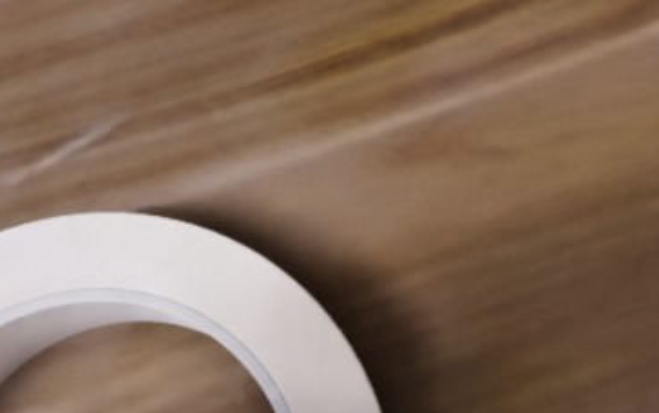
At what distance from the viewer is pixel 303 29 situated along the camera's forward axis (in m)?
0.180

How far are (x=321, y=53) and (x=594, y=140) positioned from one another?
0.239 ft

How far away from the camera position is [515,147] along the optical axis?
0.165 m

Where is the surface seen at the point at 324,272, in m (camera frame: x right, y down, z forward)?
(-0.001, 0.016, 0.158)

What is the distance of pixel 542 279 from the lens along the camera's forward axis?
6.04 inches

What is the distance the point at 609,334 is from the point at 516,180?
4.3 cm

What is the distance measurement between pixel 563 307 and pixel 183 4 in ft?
0.407

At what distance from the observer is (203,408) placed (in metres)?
0.150

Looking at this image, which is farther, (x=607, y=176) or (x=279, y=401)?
(x=607, y=176)

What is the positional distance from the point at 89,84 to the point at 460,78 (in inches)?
3.71

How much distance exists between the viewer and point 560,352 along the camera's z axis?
14.8 cm

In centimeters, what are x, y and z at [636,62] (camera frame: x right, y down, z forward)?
(7.9, -3.7, 17.0)

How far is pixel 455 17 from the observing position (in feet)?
0.583

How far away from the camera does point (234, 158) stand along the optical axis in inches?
6.66

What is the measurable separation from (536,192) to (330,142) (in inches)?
2.06

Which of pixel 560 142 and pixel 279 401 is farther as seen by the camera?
pixel 560 142

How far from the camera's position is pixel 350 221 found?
162 millimetres

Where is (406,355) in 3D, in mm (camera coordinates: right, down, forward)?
(18, 34, 150)

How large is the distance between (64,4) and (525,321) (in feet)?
0.472

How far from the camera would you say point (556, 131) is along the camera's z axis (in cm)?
16.5
